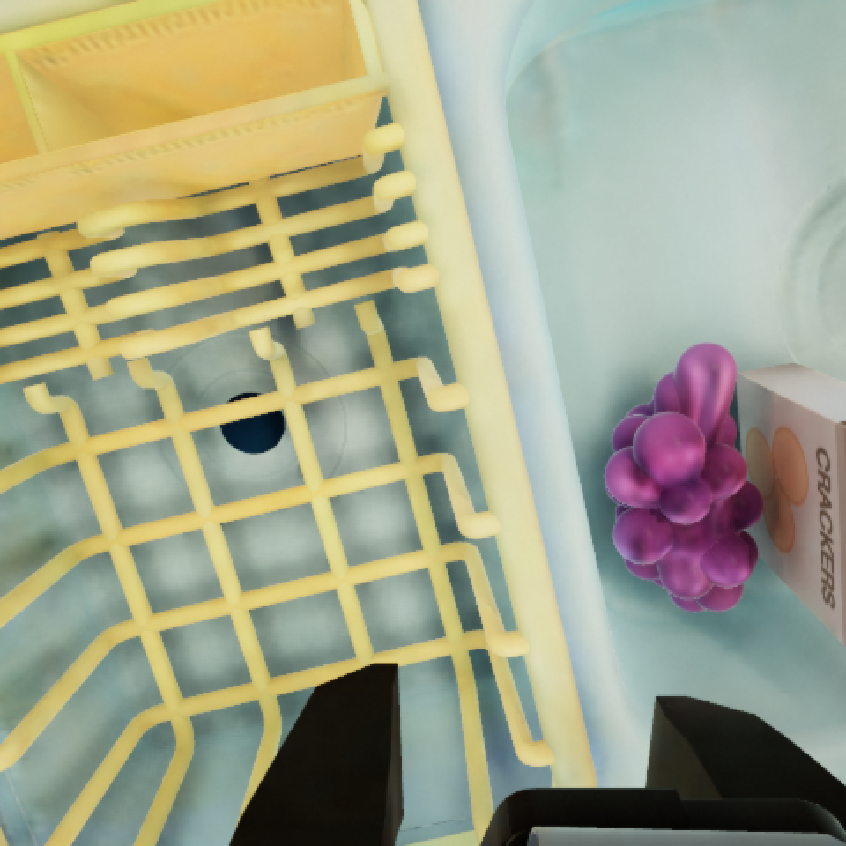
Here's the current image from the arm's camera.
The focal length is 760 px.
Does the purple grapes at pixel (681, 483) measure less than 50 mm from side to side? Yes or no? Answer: Yes.
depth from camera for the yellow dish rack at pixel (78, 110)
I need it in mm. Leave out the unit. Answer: 140
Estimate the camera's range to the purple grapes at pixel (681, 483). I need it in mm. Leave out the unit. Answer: 166
